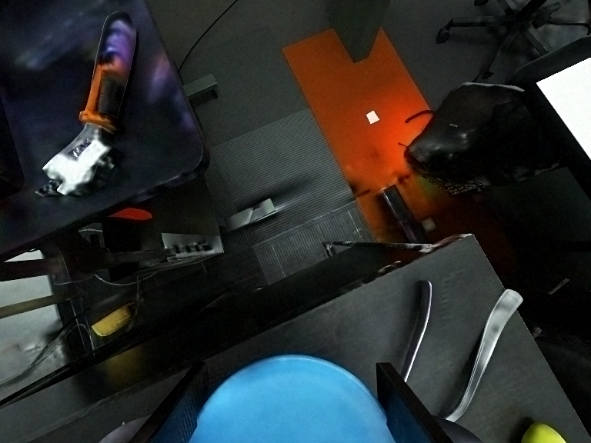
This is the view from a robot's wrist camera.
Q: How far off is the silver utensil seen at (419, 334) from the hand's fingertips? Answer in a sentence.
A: I'd put it at 102 millimeters.
